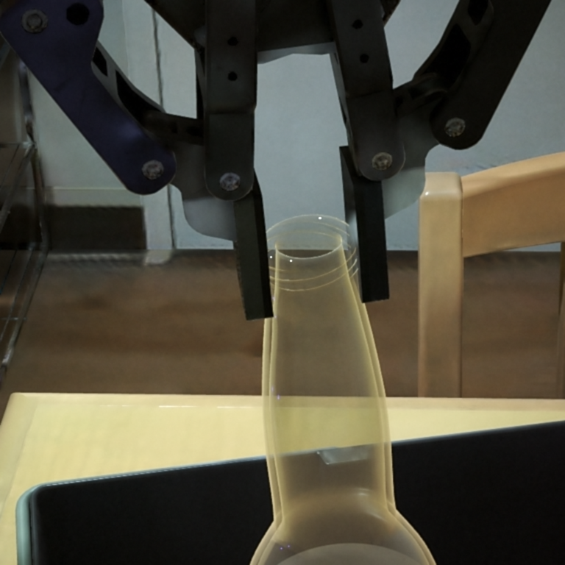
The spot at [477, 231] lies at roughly 1.238 m from the camera.
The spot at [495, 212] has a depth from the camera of 1.236 m.
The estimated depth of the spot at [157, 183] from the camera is 0.413 m.
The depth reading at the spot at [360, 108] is 0.410 m.
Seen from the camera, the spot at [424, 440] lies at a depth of 0.573 m.
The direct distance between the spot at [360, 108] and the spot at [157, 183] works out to 0.052 m.
